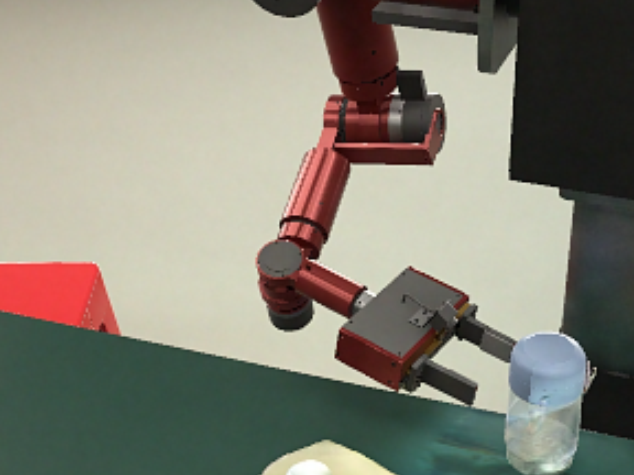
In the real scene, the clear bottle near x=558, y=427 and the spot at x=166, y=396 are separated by 0.47 m, point to point.
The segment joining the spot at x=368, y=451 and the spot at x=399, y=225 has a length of 1.88 m.
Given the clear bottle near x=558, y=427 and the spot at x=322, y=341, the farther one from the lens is the spot at x=322, y=341.
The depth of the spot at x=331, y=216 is 1.47 m.
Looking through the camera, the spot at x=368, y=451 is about 1.31 m away.
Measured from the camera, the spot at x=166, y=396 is 1.41 m away.
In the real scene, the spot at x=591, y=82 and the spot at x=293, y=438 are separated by 0.51 m, point to point.
